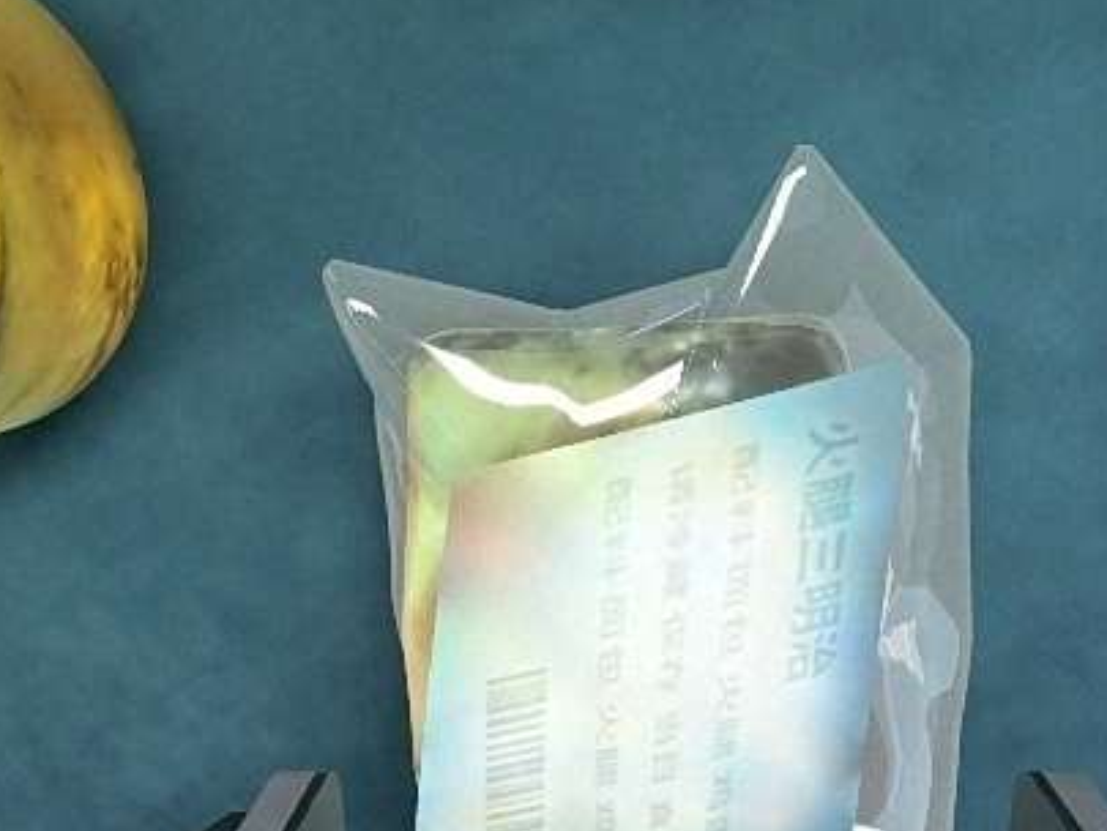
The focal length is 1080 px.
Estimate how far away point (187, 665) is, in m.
0.23
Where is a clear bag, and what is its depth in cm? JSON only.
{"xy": [703, 572], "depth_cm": 17.7}
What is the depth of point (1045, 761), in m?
0.24
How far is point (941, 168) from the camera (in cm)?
20.3
